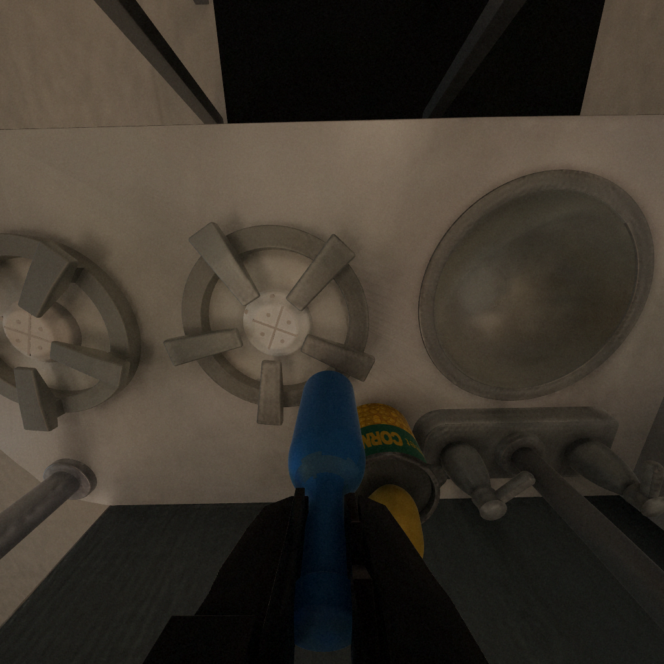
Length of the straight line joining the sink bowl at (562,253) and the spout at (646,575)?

roughly 201 mm

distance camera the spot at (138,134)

roughly 142 mm

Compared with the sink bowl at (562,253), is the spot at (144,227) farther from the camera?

no

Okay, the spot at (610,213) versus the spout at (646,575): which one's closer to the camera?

the spout at (646,575)

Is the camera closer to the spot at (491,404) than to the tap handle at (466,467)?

no

